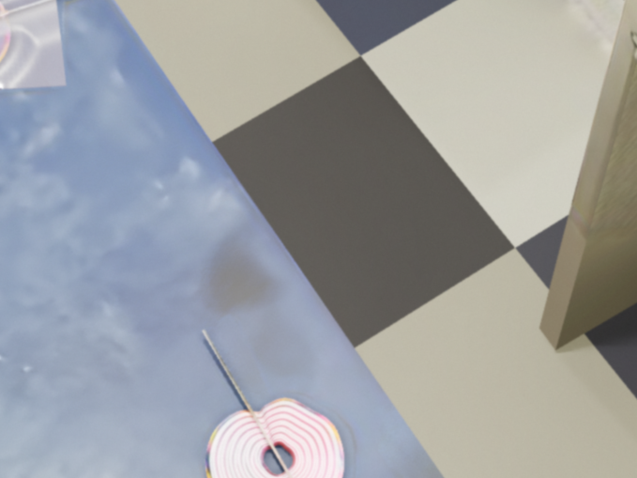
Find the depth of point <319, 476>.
about 2.24 m
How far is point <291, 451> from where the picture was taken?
about 2.25 m
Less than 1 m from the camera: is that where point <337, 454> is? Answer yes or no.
no
